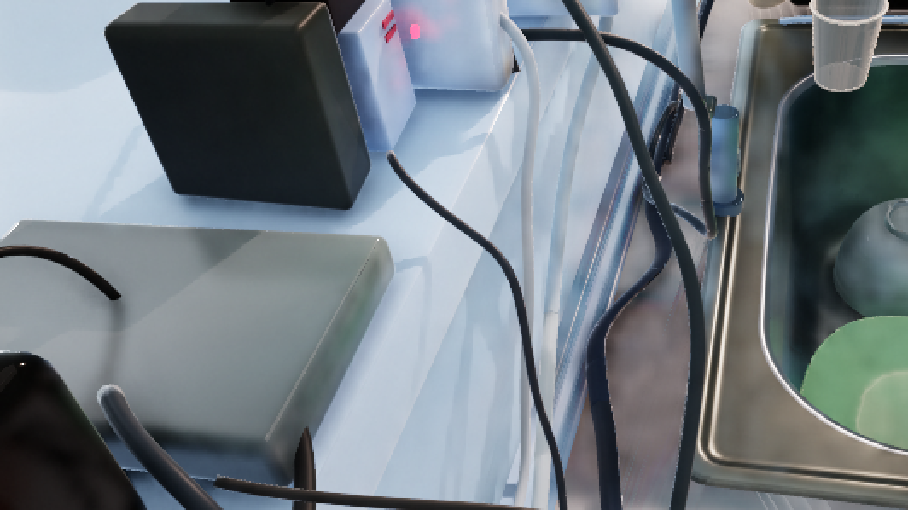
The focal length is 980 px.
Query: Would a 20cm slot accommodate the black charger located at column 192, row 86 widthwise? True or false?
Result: true
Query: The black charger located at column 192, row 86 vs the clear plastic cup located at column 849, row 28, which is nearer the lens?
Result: the black charger
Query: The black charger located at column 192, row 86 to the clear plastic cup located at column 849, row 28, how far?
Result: ~61.5cm
